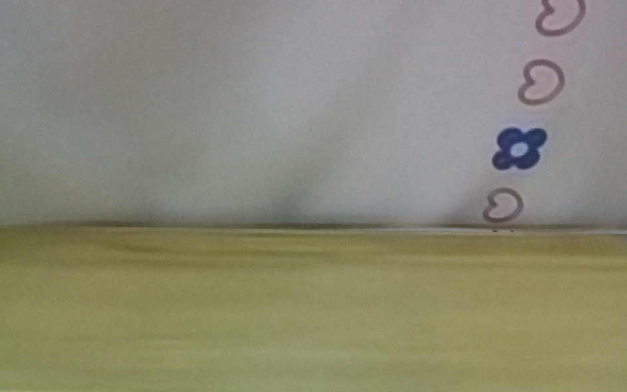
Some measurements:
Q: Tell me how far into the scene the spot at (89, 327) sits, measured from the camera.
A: 16.1 in.
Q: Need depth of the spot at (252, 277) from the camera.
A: 17.2 in.
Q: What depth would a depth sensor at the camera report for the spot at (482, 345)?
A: 15.7 in.
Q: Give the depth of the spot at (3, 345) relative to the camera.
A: 15.8 in.
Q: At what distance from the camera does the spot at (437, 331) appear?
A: 16.0 in.
